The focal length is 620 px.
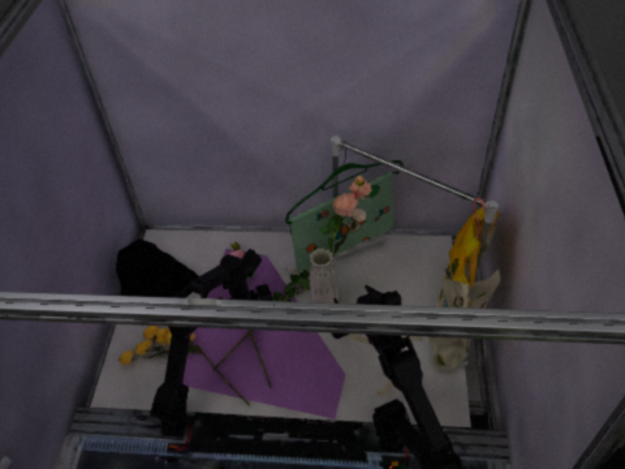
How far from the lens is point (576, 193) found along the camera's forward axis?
4.011 ft

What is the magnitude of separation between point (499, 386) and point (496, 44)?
965 mm

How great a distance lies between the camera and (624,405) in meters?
0.980

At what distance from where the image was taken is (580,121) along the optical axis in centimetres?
120.7

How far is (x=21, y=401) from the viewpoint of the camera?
5.047 feet

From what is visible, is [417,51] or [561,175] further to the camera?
[417,51]

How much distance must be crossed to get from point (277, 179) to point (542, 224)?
0.949m

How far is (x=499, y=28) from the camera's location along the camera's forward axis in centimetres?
164.7

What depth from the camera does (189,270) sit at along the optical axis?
2137 mm

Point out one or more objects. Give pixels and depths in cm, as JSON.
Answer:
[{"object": "white ribbed vase", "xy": [327, 272], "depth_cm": 187.2}, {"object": "clothes rack", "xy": [426, 179], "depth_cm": 161.7}, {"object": "peach rose stem", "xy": [347, 203], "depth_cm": 173.5}, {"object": "yellow rose stem", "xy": [167, 335], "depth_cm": 194.8}, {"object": "green clothes hanger", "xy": [352, 164], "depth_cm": 179.8}]

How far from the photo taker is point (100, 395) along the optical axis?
185.7 cm

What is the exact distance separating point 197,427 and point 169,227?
82.3cm

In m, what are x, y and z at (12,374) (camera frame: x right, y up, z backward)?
(-0.727, -0.339, -1.493)

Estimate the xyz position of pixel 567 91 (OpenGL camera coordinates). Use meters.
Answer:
(0.518, 0.290, -1.284)

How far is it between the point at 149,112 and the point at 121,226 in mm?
423

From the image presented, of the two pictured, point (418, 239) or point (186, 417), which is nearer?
point (186, 417)

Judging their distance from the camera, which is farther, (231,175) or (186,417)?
(231,175)

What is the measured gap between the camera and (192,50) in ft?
5.765
